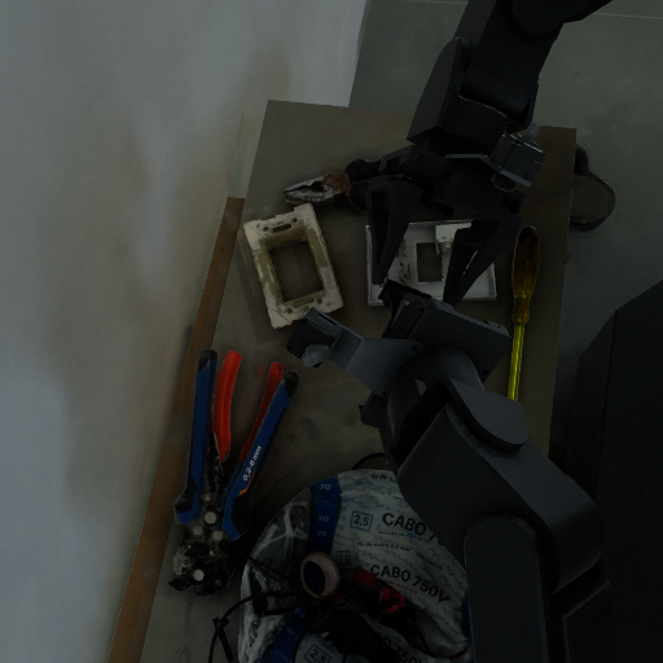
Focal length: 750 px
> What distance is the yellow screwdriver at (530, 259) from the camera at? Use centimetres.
71.1 cm
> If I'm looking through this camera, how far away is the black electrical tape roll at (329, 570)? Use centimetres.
62.9 cm
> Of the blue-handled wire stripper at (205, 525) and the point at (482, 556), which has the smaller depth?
the point at (482, 556)
